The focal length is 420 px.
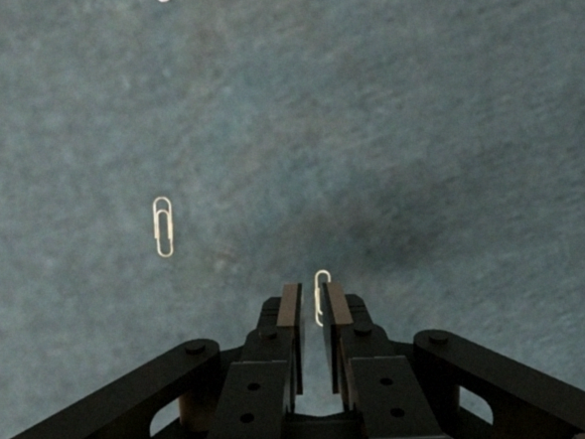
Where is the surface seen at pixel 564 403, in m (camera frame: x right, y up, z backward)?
(0.052, -0.035, -0.079)

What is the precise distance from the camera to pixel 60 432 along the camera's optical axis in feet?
0.262

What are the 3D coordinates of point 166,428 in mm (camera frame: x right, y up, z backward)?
(-32, -53, -108)

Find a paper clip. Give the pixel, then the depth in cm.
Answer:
(171, 228), 19.4 cm

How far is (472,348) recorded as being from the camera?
0.101 metres

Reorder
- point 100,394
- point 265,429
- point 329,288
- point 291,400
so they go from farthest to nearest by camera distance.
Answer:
point 329,288 → point 291,400 → point 100,394 → point 265,429

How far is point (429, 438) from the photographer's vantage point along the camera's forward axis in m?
0.063

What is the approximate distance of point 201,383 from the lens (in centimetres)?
10.3

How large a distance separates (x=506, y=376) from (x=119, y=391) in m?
0.083

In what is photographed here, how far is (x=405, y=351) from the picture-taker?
110mm

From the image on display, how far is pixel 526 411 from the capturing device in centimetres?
8.1

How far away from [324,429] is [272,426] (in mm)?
12

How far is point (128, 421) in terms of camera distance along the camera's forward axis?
86 millimetres

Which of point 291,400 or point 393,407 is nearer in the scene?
point 393,407

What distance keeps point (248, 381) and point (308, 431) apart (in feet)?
0.048

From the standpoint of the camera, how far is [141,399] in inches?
3.48

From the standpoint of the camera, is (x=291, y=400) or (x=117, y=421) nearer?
(x=117, y=421)

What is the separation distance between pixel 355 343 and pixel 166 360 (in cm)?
4.7
